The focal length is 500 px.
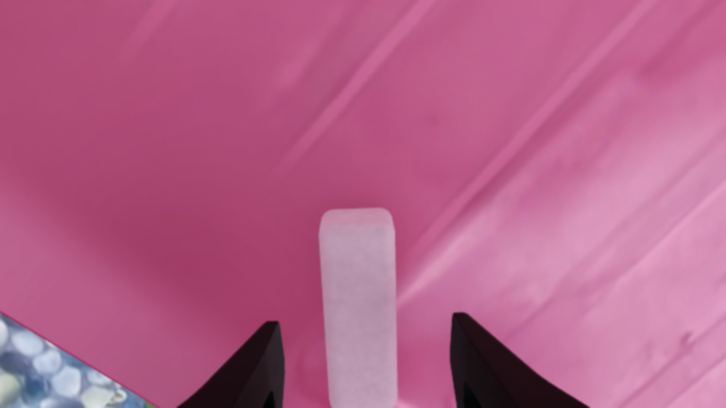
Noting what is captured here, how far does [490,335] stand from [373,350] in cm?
3.2

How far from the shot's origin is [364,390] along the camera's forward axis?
0.398 feet

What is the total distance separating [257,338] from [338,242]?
0.026 metres

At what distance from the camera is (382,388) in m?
0.121

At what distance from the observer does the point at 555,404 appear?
0.231ft

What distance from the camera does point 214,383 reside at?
0.081 metres

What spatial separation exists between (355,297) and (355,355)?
0.015m

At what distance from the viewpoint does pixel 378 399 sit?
12.2cm

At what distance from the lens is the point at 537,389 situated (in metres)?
0.075

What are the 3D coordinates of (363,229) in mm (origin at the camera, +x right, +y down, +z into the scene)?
(0, 6, 109)

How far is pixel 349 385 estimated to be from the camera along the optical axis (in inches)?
4.76

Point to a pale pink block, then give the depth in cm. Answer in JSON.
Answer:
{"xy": [371, 302], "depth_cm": 11.4}

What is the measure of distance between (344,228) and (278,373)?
34 millimetres

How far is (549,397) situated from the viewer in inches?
2.86

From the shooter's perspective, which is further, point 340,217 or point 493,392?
point 340,217

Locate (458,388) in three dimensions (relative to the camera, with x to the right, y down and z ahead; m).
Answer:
(0.020, 0.039, 0.107)

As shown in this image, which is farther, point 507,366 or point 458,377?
point 458,377
